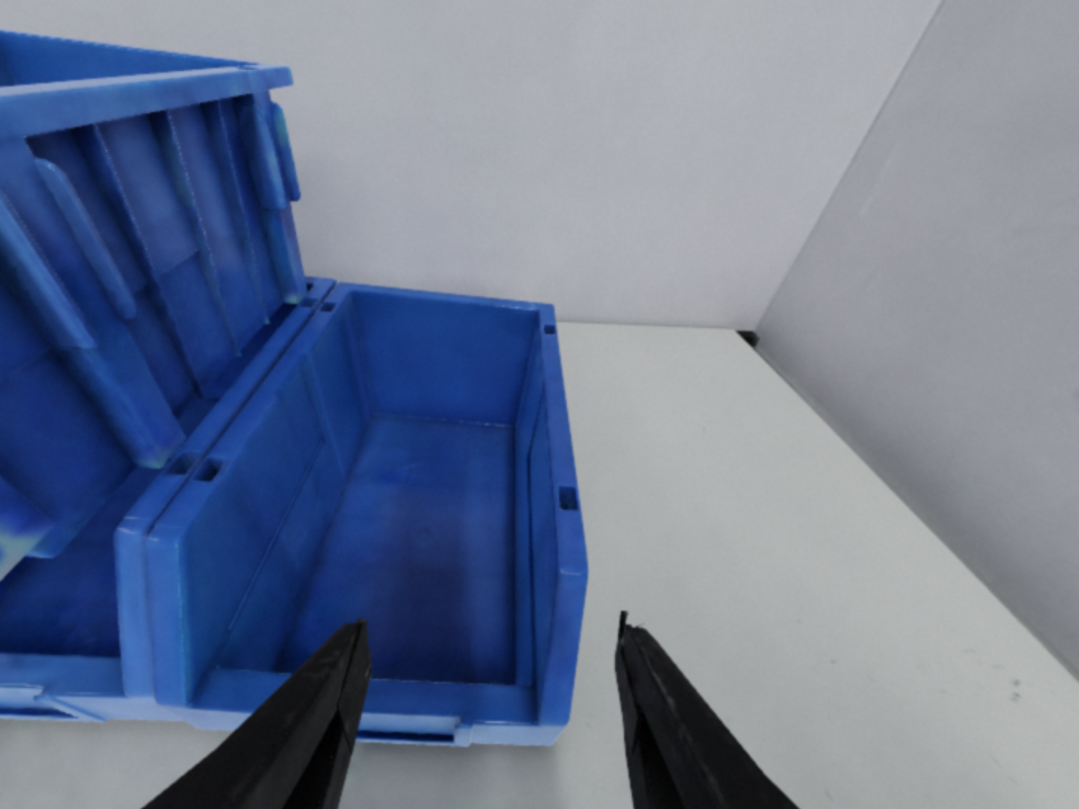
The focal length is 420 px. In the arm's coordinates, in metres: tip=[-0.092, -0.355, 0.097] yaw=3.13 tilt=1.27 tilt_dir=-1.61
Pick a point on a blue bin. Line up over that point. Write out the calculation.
Blue bin: pixel (484, 587)
Where the gripper would land: (466, 772)
Error right in the image ≈ 0.002 m
Error up in the image ≈ 0.086 m
Image right, in the arm's axes = (cos(yaw), sin(yaw)) = (cos(3.13), sin(3.13)) = (-1.000, 0.012)
Image up, in the arm's axes = (-sin(yaw), cos(yaw)) = (-0.012, -1.000)
Move = error right × image right + error up × image up = 0.002 × (-1.000, 0.012) + 0.086 × (-0.012, -1.000) = (-0.003, -0.086) m
Target = tip + move = (-0.092, -0.355) + (-0.003, -0.086) = (-0.095, -0.441) m
Distance to move = √((-0.003)² + (-0.086)²) = 0.086 m
Lined up to begin with (within 0.02 m)? 0.086 ≥ 0.02, so no
